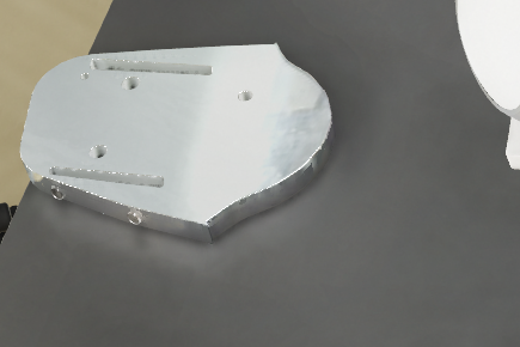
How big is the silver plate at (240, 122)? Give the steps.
Real size ≈ 22.6 cm
Opposite edges: (20, 154), (334, 139)
Size in pixels = sqrt((334 - 20)^2 + (154 - 139)^2) = 314 px
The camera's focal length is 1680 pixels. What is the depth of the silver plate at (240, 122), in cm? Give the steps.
Depth = focal length * real size / size in pixels = 1680 * 22.6 / 314 = 120.9 cm
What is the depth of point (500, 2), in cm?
68.3
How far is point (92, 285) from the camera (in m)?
1.133
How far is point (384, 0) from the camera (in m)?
1.297
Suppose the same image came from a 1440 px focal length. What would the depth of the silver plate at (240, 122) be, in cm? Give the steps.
Depth = focal length * real size / size in pixels = 1440 * 22.6 / 314 = 103.6 cm
